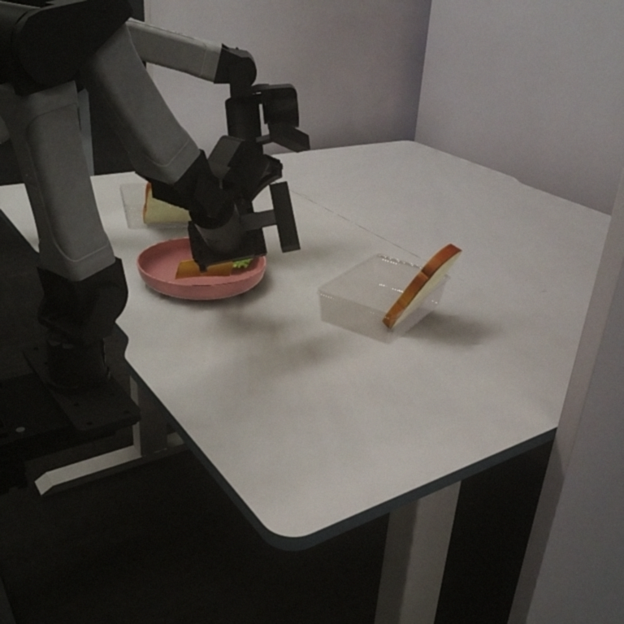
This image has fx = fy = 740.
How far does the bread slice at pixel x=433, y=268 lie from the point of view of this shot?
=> Approximately 1.02 m
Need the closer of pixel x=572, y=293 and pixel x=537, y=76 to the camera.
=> Pixel x=572, y=293
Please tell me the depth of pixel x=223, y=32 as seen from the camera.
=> Approximately 1.73 m
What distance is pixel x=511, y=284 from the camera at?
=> Approximately 1.27 m
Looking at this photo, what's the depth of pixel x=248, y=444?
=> Approximately 0.82 m
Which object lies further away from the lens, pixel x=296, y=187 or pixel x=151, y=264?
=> Pixel x=296, y=187
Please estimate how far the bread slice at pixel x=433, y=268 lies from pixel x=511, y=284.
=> Approximately 0.31 m
